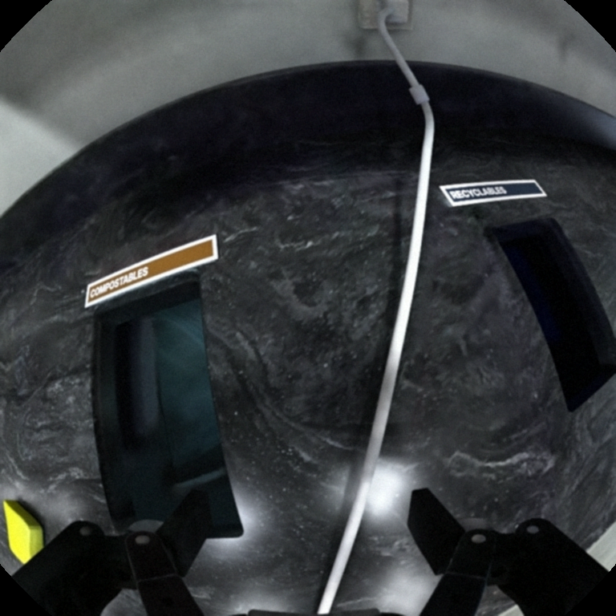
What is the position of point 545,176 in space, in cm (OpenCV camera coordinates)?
(36.6, -20.3, 27.7)

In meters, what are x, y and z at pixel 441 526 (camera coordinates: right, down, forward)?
(0.044, 0.072, 0.064)

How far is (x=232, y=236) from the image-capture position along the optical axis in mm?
265

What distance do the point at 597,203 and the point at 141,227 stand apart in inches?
27.48

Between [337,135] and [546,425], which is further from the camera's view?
[337,135]

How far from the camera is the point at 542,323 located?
0.408 m

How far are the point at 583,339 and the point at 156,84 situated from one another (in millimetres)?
720

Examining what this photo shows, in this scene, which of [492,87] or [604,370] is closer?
[604,370]

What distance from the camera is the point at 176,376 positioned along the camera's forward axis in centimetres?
43.1

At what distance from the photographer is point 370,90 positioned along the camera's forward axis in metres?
0.264

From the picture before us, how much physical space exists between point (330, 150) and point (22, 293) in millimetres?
535

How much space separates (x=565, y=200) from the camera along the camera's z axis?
25.8cm

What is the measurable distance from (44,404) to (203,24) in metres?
0.460

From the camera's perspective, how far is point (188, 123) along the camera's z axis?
0.832ft

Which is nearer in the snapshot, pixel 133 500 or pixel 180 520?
pixel 180 520

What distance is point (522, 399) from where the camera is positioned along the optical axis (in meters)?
0.177

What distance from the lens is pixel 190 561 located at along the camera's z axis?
0.206 feet
